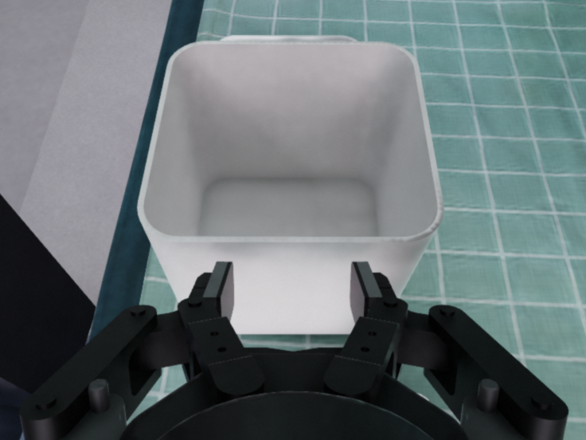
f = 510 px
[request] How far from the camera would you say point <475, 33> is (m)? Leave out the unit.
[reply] 0.515
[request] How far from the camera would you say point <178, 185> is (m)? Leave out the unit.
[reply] 0.318
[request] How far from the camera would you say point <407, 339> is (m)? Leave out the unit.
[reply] 0.172
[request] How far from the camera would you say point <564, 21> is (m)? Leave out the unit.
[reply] 0.527
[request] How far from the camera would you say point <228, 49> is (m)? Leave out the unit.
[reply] 0.308
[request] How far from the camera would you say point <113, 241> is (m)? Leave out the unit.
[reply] 0.388
